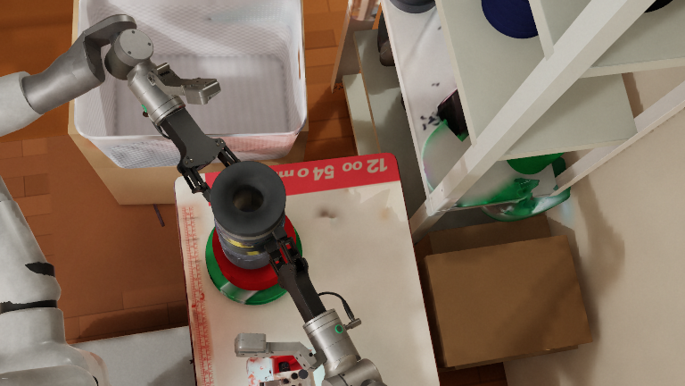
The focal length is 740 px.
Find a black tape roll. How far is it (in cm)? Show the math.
Pixel: (237, 196)
Endpoints: (211, 208), (285, 208)
Size in the image = 285 − 211 = 74 px
Actual size ≈ 10.9 cm
Depth = focal length × actual size ÷ size in the image = 740 × 10.9 ÷ 74 = 109.0 cm
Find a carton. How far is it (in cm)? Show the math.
Pixel: (522, 305)
Endpoints: (495, 244), (514, 355)
Size in the image = √((514 − 495)² + (355 − 244)²) = 113 px
Actual size ≈ 26.0 cm
Depth = focal length × actual size ÷ size in the image = 740 × 26.0 ÷ 113 = 170.3 cm
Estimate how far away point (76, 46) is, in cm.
116.4
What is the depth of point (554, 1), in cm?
103.9
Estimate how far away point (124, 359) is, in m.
2.107
